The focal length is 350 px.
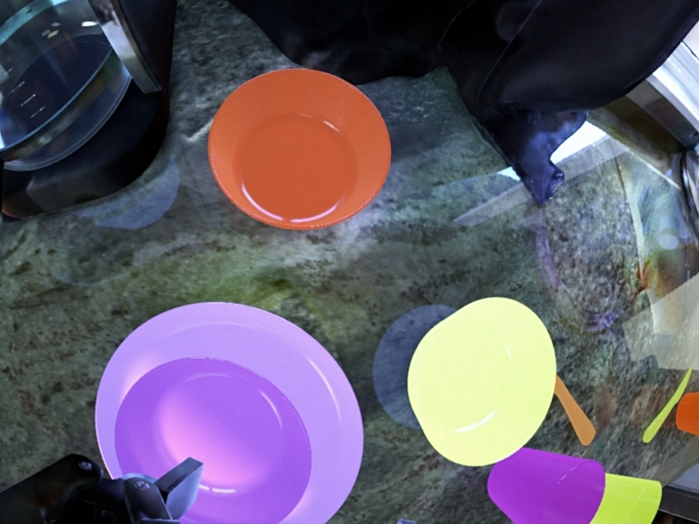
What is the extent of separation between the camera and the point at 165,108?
0.746 feet

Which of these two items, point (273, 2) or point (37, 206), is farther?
point (273, 2)

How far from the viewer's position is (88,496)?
68mm

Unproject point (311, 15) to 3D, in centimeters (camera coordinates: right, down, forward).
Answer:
(-3.5, -23.5, 27.5)

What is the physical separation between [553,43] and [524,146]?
0.114 m

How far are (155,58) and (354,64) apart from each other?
0.162 meters

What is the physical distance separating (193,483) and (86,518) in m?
0.049

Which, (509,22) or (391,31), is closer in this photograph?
(509,22)

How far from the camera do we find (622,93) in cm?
26.2

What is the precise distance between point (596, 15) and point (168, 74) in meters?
0.356

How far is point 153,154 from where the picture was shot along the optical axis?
228 mm

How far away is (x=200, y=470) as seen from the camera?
118 millimetres

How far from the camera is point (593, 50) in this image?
21.4cm

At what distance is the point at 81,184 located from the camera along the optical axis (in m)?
0.198

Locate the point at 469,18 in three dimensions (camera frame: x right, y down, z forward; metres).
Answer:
(0.116, -0.235, 0.268)

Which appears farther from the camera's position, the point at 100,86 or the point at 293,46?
the point at 293,46

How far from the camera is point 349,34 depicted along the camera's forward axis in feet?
0.888
